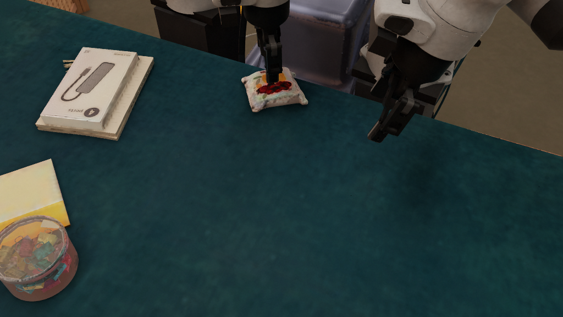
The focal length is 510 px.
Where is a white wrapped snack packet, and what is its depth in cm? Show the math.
Location: (269, 97)
Edges: (246, 93), (298, 85)
Apparent size = √((298 - 246)² + (93 - 85)²) = 53 px
Actual size ≈ 9.8 cm
Depth = focal length · actual size / apparent size = 510 · 9.8 / 53 = 94.3 cm
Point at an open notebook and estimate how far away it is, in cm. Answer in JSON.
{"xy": [142, 73], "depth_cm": 98.9}
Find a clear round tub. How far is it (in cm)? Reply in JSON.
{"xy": [53, 285], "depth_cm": 70.1}
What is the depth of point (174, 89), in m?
0.98
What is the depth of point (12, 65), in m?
1.03
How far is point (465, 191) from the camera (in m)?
0.83
